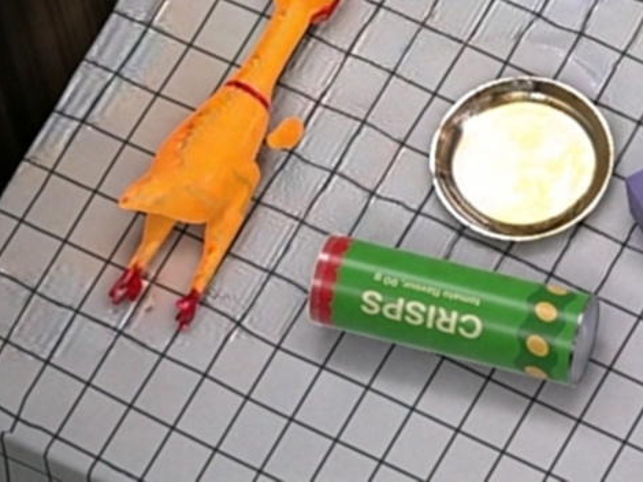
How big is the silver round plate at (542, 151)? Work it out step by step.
Actual size ≈ 13.9 cm
Edge pixels: (431, 158), (614, 158)
Apparent size = 614 − 431 = 183 px
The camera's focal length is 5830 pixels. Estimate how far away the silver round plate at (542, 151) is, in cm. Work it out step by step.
Distance = focal length × actual size / apparent size = 5830 × 13.9 / 183 = 442.8 cm
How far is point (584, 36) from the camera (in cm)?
448.1
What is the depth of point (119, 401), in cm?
435.7
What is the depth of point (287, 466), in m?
4.32
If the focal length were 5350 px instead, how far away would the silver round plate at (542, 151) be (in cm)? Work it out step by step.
Distance = focal length × actual size / apparent size = 5350 × 13.9 / 183 = 406.4 cm
